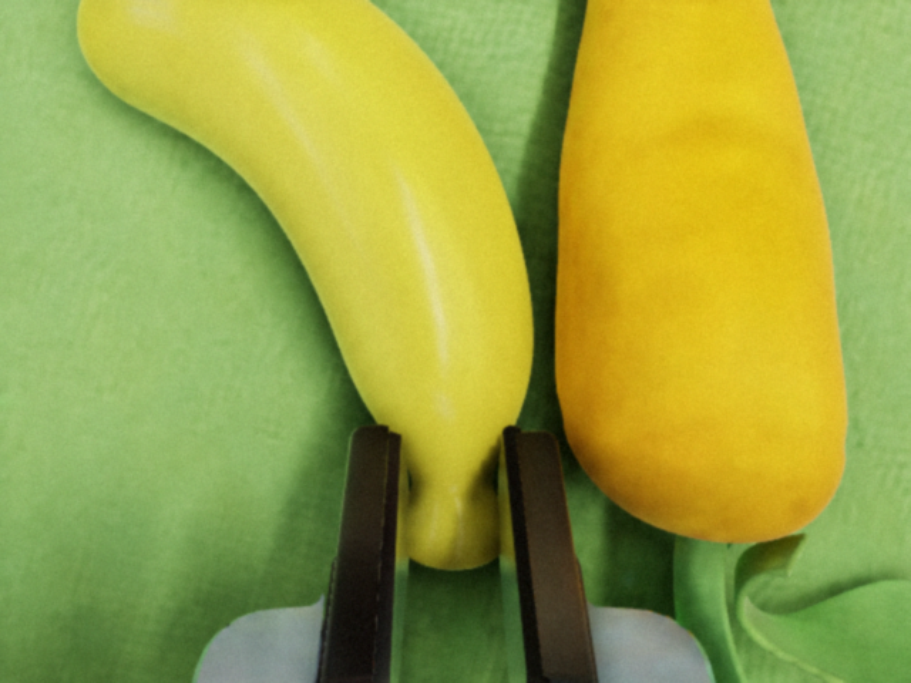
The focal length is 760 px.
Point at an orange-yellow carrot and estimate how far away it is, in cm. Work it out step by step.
Position in the image: (706, 235)
Opposite edges: (556, 385), (838, 321)
Size in the image = sqrt((838 - 556)^2 + (385 - 321)^2) = 289 px
Actual size ≈ 3.4 cm
Distance = focal length * actual size / size in the image = 760 * 3.4 / 289 = 8.9 cm
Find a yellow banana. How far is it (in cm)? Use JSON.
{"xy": [406, 174], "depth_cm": 9.0}
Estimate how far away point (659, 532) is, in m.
0.121
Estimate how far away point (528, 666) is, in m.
0.073
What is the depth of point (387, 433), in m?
0.099
